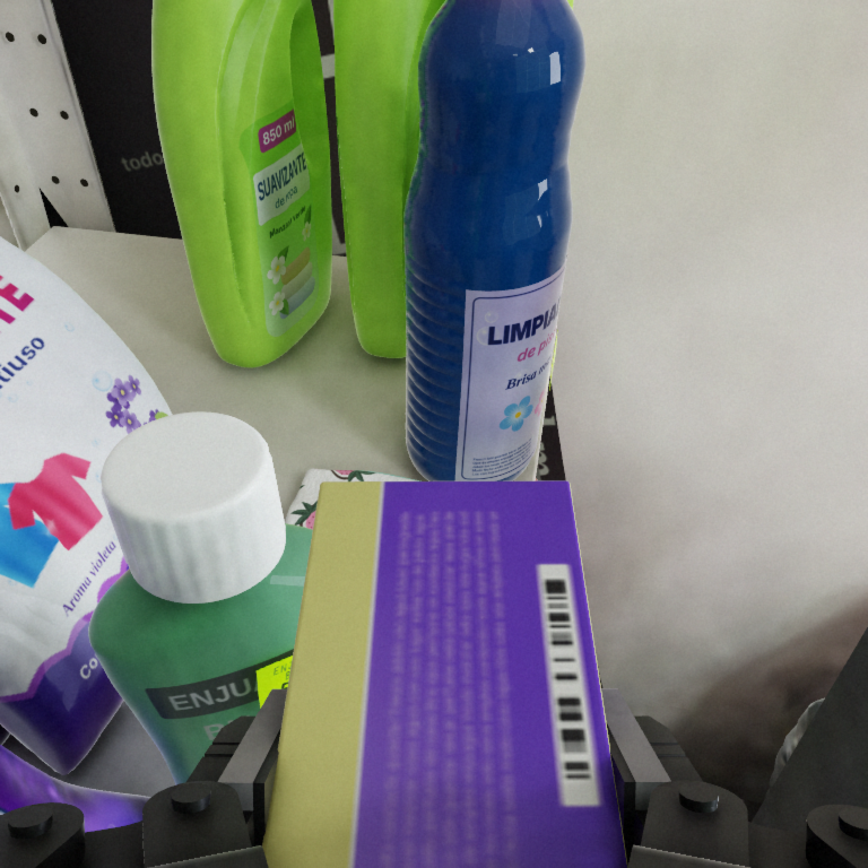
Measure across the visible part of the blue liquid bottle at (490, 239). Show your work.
Physical span ~ 7.3 cm
Edge pixels: (403, 232), (568, 246)
Span in pixels = sqrt((568 - 403)**2 + (246 - 232)**2) = 166 px
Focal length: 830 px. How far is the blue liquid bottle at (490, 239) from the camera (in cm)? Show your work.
Depth = focal length * physical span / span in pixels = 830 * 7.3 / 166 = 36.5 cm
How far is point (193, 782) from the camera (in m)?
0.113
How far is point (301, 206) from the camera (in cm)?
50.2
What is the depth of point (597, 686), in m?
0.132
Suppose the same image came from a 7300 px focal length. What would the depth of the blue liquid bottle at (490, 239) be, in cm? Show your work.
Depth = focal length * physical span / span in pixels = 7300 * 7.3 / 166 = 321.0 cm
